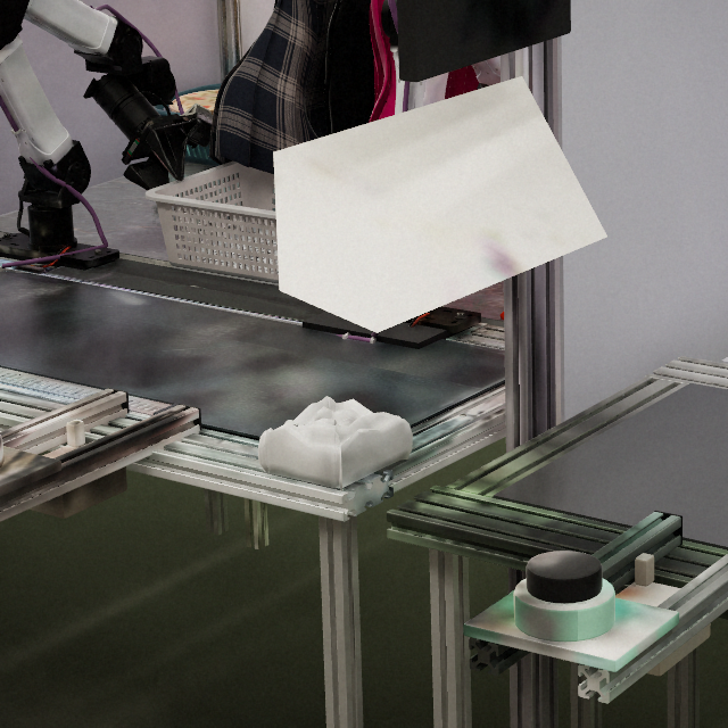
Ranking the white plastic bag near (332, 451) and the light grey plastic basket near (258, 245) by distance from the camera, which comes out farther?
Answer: the light grey plastic basket
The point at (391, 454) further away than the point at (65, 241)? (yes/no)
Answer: no
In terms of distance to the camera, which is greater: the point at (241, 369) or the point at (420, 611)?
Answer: I think the point at (420, 611).
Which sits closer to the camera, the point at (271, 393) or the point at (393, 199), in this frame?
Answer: The point at (393, 199) is nearer the lens.
